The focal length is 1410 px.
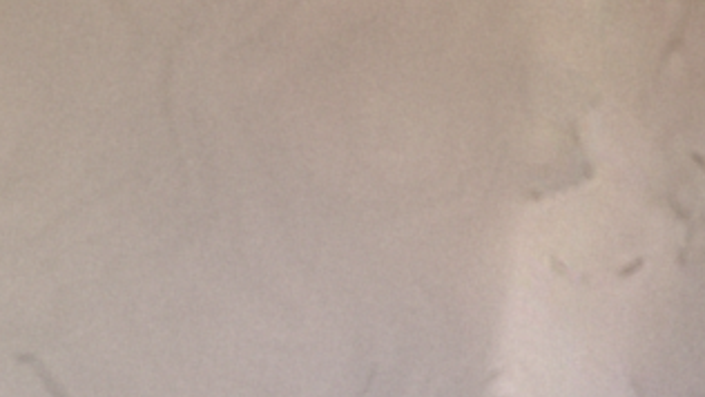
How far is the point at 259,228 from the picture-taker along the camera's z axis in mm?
637

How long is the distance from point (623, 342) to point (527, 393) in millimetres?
54

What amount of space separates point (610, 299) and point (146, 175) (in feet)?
0.71

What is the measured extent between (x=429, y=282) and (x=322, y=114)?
0.10 meters

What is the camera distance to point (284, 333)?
667mm

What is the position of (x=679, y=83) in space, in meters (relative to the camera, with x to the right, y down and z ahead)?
(0.136, -0.048, 0.579)

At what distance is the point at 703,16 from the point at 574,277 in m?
0.14

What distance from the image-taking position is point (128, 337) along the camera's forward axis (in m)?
0.68

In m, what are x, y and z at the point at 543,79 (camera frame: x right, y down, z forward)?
(0.080, -0.050, 0.584)

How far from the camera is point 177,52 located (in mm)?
595

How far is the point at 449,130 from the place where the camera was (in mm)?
601

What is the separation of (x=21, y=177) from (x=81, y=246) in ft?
0.14

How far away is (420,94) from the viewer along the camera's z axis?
59.4 centimetres

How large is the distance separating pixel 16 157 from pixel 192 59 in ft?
0.31

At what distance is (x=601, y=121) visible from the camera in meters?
0.59

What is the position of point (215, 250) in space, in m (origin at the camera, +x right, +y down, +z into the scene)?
(-0.061, 0.023, 0.646)

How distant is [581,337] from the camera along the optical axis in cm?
65.2

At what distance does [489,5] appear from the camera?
569mm
